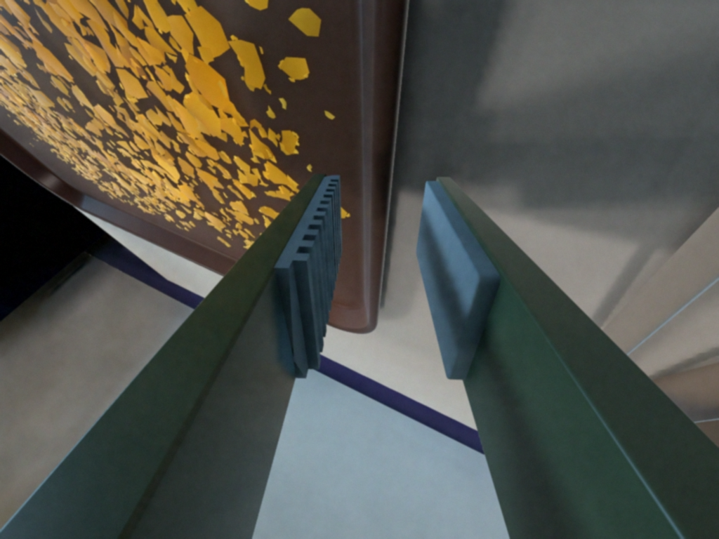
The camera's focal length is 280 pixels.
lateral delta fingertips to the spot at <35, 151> left 332 millimeters
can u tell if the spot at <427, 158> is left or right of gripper right
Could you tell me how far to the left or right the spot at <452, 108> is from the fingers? right 20 millimeters
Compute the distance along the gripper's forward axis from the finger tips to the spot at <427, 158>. approximately 24 millimeters
